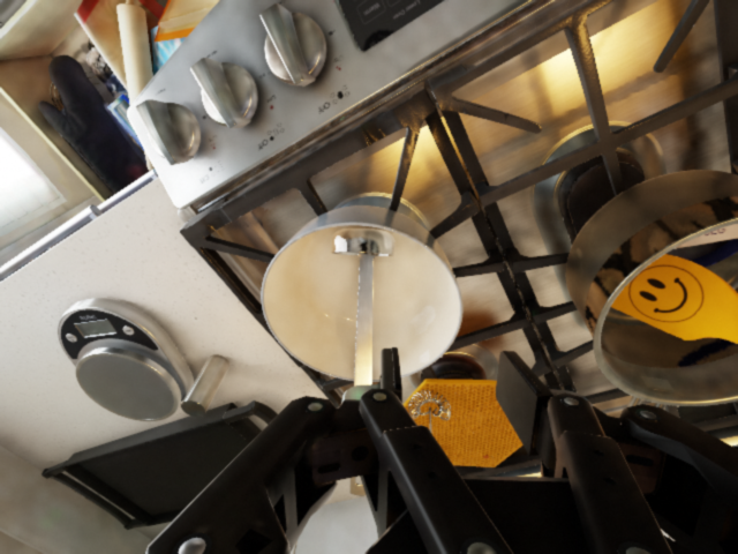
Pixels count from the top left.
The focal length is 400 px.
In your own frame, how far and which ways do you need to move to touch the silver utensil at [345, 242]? Left: 54 mm, up: 29 mm and forward: 176 mm.
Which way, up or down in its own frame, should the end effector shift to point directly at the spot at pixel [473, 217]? Up.
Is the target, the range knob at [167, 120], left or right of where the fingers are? Left.
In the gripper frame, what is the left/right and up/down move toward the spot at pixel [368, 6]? Left: 35 mm and up: 213 mm.
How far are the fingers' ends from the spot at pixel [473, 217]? 259 mm.
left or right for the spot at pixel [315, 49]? Left.
